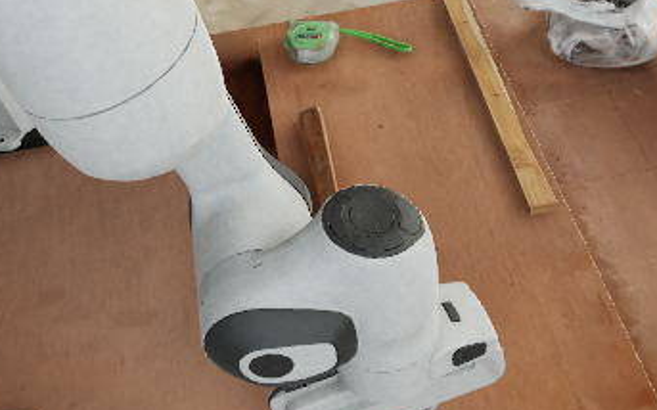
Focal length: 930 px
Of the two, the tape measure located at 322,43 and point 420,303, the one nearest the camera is point 420,303.
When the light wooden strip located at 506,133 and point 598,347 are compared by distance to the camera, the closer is point 598,347.
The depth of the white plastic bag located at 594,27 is 1.22 m.
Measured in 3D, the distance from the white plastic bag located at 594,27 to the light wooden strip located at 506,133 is 0.24 m.
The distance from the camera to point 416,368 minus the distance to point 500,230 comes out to -0.30 m.
